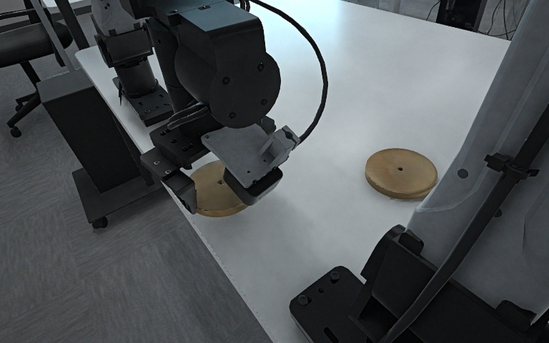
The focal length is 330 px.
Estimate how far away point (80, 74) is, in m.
1.276
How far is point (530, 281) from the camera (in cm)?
12.3
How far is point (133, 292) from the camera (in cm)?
114.6
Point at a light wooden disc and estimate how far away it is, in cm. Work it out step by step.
Position in the image: (382, 172)
Edge pixels: (366, 165), (435, 182)
Apparent size = sqrt((435 - 366)**2 + (182 - 165)**2) = 71 px
Actual size ~ 8.9 cm
Distance from the camera = focal length * actual size / apparent size = 330 * 8.9 / 71 = 41.4 cm
